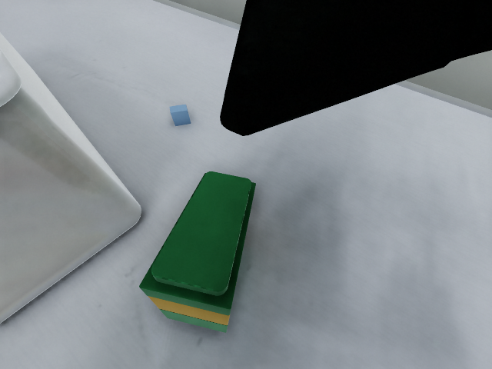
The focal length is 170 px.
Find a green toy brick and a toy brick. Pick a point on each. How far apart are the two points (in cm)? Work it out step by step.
Green toy brick: pixel (214, 219), depth ~ 7.5 cm
Toy brick: pixel (215, 318), depth ~ 7.0 cm
Gap across the image ~ 3.9 cm
Depth gap = 7.5 - 7.0 = 0.5 cm
Distance = sqrt(gap across the image**2 + depth gap**2) = sqrt(3.9**2 + 0.5**2) = 3.9 cm
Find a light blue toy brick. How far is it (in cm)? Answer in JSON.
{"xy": [179, 117], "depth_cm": 16.8}
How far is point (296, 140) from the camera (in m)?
0.174
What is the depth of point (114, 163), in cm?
14.9
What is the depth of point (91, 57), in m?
0.234
